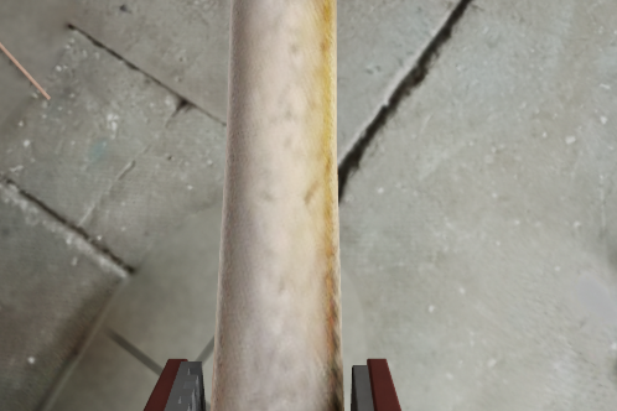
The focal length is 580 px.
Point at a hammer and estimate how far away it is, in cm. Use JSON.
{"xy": [263, 244], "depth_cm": 10.9}
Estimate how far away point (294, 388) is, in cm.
10.3
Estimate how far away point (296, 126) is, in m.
0.115
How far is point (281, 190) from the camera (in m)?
0.112
